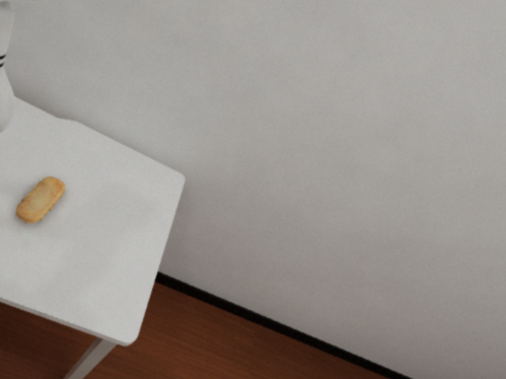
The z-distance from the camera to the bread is 36.1 in.
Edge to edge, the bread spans 2.7 in.
